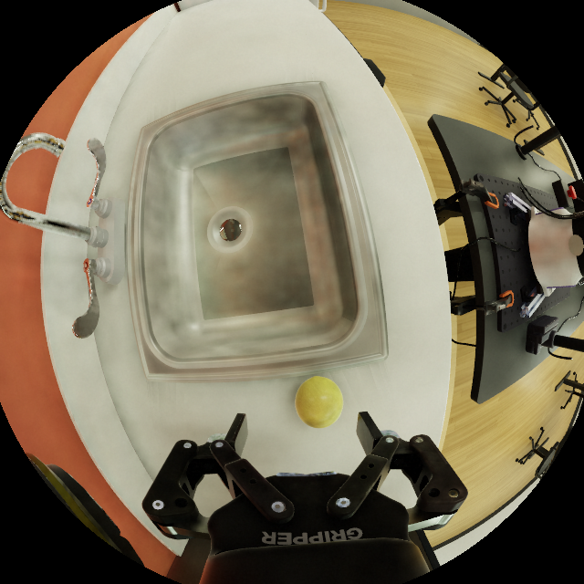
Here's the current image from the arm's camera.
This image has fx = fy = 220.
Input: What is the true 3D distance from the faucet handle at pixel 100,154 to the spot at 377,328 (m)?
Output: ~0.495 m
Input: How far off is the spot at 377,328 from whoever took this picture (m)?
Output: ~0.256 m
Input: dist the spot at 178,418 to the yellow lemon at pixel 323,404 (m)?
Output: ~0.241 m
